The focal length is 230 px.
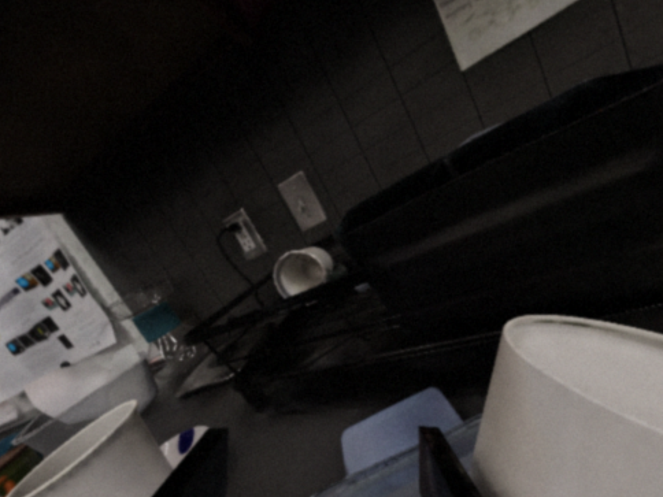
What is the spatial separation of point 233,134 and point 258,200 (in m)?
0.14

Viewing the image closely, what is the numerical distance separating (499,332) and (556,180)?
99 millimetres

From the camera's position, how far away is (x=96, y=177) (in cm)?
59.8

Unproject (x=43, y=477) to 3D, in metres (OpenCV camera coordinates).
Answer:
(-0.228, 0.182, 0.192)

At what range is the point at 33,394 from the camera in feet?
1.53

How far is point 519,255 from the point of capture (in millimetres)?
116

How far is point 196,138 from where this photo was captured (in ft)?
1.67

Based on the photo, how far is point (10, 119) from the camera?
401 millimetres

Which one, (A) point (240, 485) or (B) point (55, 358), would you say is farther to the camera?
(B) point (55, 358)

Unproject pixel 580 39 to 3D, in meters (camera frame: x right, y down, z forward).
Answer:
(0.365, -0.307, 0.328)

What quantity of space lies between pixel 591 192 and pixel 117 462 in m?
0.34

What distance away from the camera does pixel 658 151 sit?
3.30 inches

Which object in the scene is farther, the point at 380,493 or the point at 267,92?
the point at 267,92

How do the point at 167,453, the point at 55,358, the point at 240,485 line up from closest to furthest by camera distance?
the point at 240,485
the point at 167,453
the point at 55,358

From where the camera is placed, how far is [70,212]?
65.1cm

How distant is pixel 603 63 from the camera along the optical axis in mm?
329

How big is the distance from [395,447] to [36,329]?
65.13 inches

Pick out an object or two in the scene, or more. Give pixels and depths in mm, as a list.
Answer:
- black dish rack (365, 348): 265 mm
- cutlery holder (573, 177): 94 mm
